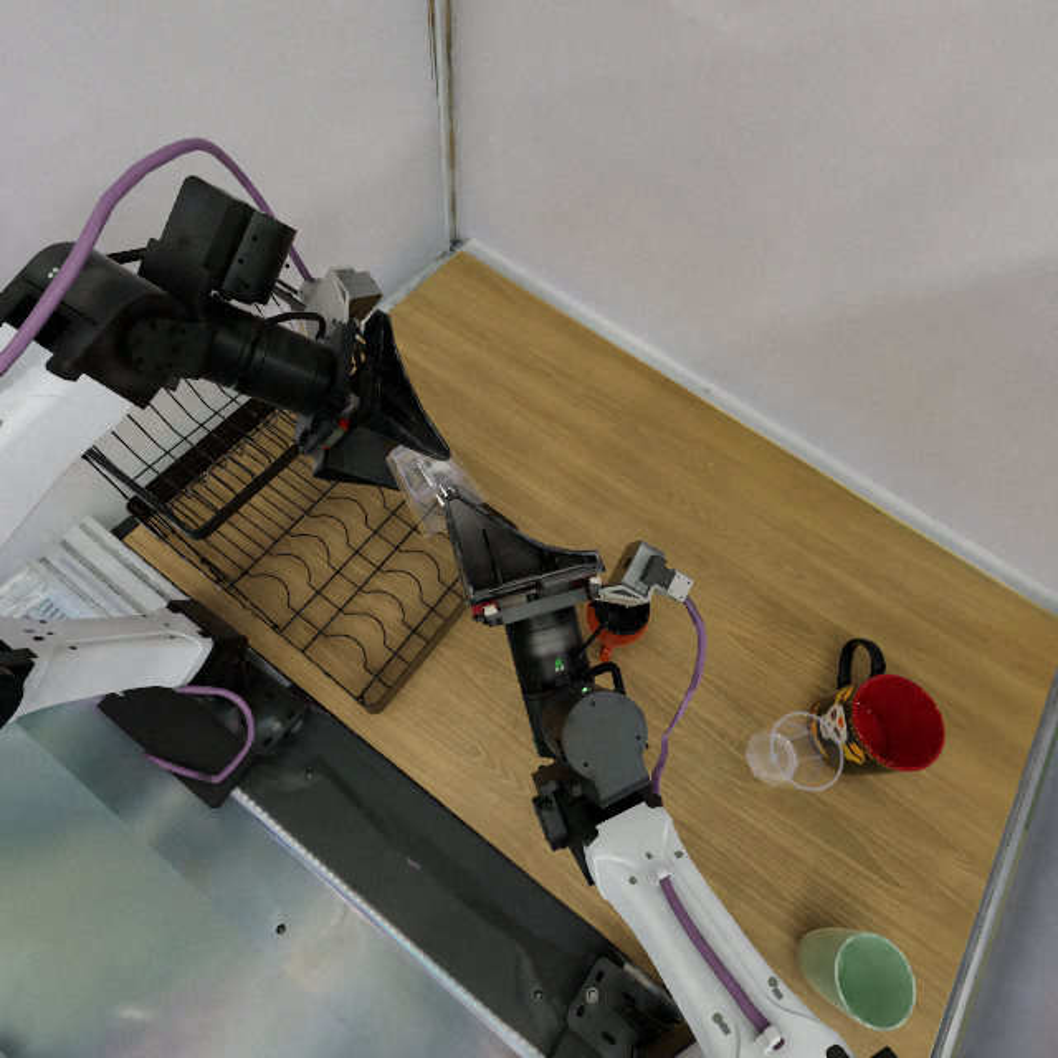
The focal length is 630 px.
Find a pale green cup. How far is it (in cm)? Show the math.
Pixel: (886, 994)
Edge pixels: (835, 1006), (883, 935)
Span in the image = √((883 - 835)² + (1006 - 935)²) = 86 px
Actual span ≈ 8.1 cm
Depth = focal length × actual span / span in the image = 630 × 8.1 / 86 = 59.3 cm
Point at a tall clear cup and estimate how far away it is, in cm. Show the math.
Pixel: (804, 757)
Edge pixels: (747, 746), (842, 754)
Span in the image = √((842 - 747)² + (754 - 746)²) = 95 px
Actual span ≈ 10.7 cm
Depth = focal length × actual span / span in the image = 630 × 10.7 / 95 = 71.0 cm
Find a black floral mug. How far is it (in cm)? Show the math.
Pixel: (895, 734)
Edge pixels: (841, 649), (905, 771)
Span in the image = √((905 - 841)² + (771 - 649)²) = 138 px
Actual span ≈ 16.1 cm
Depth = focal length × actual span / span in the image = 630 × 16.1 / 138 = 73.5 cm
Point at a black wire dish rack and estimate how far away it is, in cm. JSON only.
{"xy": [214, 443], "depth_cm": 83.8}
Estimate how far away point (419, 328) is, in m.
1.015
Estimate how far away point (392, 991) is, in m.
0.649
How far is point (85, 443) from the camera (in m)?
0.366
